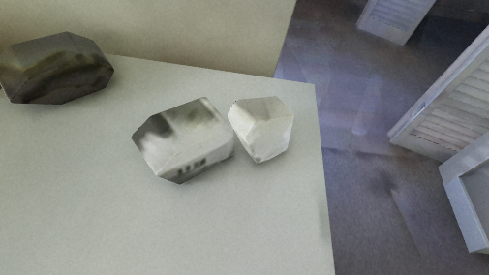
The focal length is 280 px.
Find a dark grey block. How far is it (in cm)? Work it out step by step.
Pixel: (81, 69)
Opposite edges: (45, 36), (61, 104)
Apparent span = sqrt((61 - 45)^2 + (104 - 36)^2) = 70 px
Physical span ≈ 9.6 cm
Depth = focal length * physical span / apparent span = 280 * 9.6 / 70 = 38.4 cm
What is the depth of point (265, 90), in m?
0.443
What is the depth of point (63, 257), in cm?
27.1
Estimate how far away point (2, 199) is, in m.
0.300
